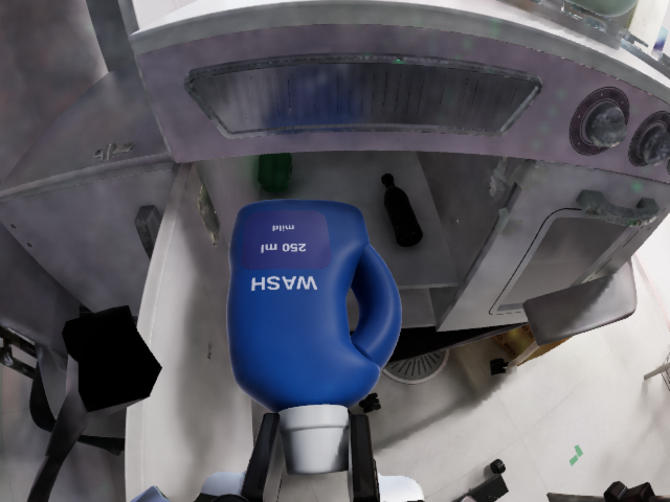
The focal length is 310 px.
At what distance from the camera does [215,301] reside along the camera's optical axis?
209mm

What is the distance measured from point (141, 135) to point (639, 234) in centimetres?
51.8

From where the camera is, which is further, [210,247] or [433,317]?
[433,317]

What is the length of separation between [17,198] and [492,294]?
509 millimetres

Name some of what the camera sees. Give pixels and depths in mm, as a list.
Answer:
- oven knob (598, 124): 142 mm
- grey door (582, 240): 268 mm

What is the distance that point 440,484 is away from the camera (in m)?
0.65

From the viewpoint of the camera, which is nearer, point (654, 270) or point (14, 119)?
point (14, 119)

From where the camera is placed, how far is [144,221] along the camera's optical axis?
194 mm

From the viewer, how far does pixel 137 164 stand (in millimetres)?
187

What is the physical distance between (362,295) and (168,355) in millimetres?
96

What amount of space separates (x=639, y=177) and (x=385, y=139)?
0.24 meters

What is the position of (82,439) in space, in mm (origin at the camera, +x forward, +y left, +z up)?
(448, 568, -425)

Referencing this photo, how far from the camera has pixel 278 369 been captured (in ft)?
0.32

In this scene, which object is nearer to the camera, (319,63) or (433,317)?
(319,63)

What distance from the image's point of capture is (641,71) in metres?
0.11

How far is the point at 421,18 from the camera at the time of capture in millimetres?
111

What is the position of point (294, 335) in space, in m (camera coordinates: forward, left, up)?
(0.106, 0.014, -0.029)

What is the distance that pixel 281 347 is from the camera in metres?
0.10
